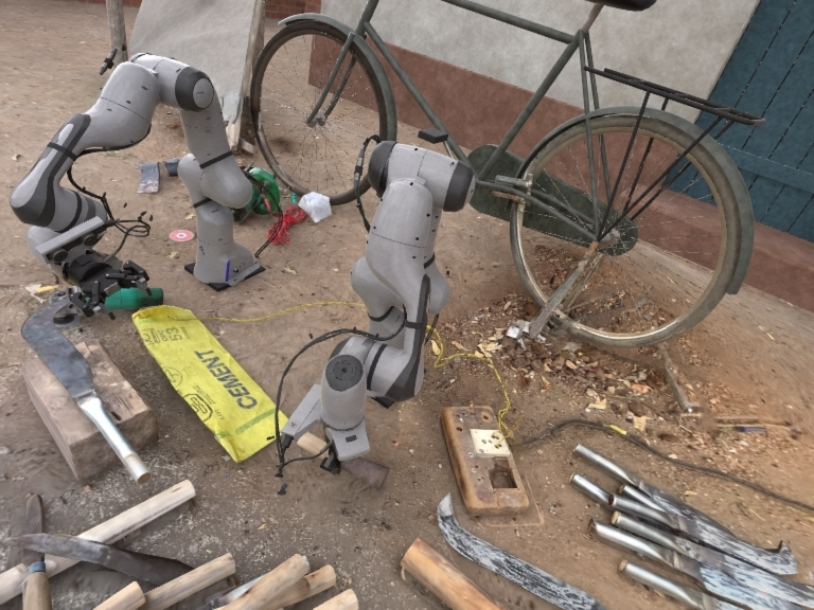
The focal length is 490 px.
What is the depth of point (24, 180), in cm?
99.0
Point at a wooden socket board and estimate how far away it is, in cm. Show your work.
Location: (492, 467)
Endpoints: (462, 406), (499, 516)
Size in pixels = √((499 - 462)² + (516 - 406)²) = 116 px
Physical size ≈ 29.6 cm
Distance = focal length × physical size / size in pixels = 490 × 29.6 / 116 = 125.0 cm
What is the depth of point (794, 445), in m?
1.52
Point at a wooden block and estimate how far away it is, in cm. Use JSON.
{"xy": [71, 428], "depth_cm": 96.4}
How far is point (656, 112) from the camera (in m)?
1.29
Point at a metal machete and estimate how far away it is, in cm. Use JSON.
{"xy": [499, 558], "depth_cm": 105.9}
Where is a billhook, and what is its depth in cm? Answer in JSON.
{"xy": [697, 600], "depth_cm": 106.3}
